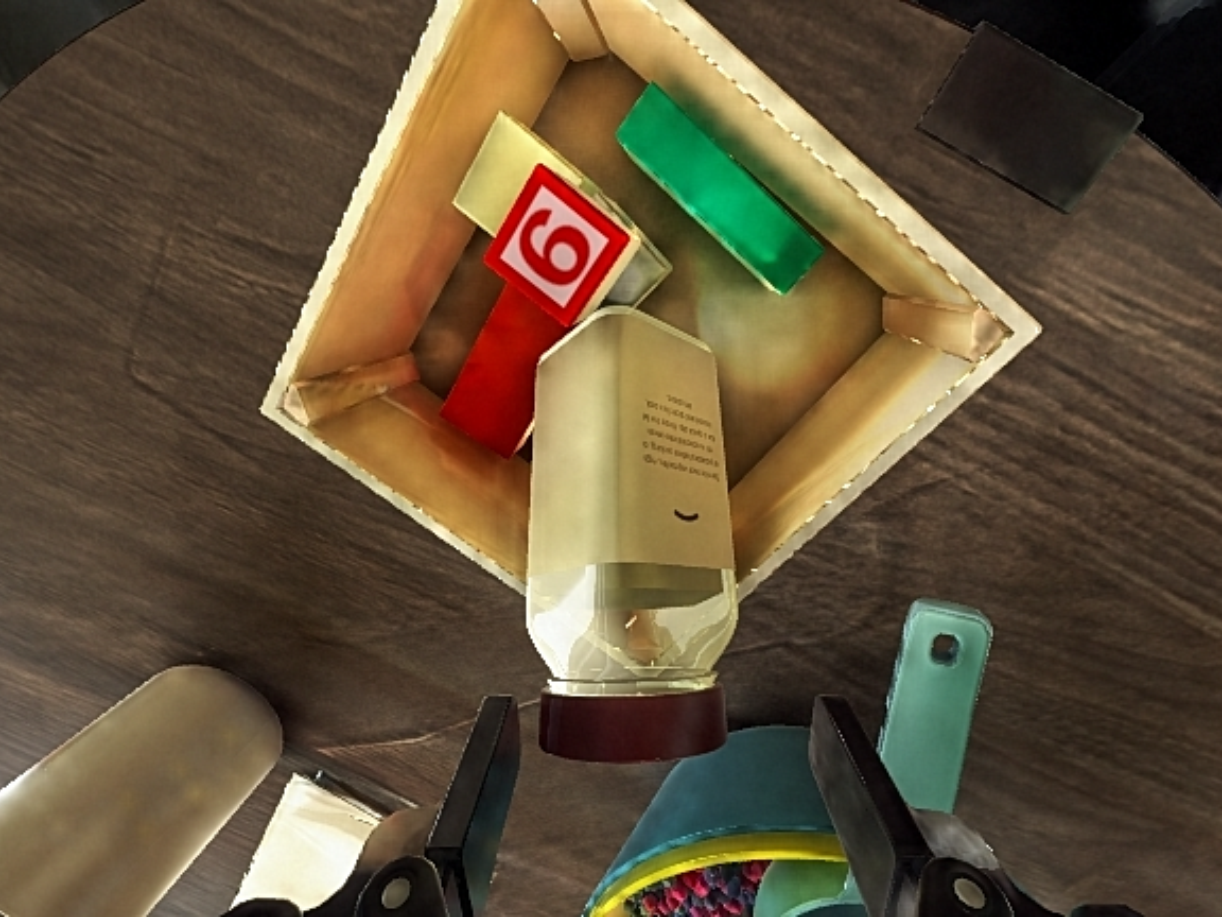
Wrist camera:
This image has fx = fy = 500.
Between the light teal utensil seen at [947, 684] and the number block seen at [546, 245], the one more in the foreground is the number block.
The real-world length of the spice jar seen at [599, 472] comes to approximately 0.089 metres.
At its longest, the green block seen at [711, 179] measures roughly 0.057 metres.
The distance separating the yellow dish seen at [817, 841] and the green block seen at [711, 179] is roughly 0.188 metres.
For the number block seen at [546, 245], the width is 0.029 metres.
The distance between the camera and the spice jar seen at [599, 472] comes out to 0.113 metres.
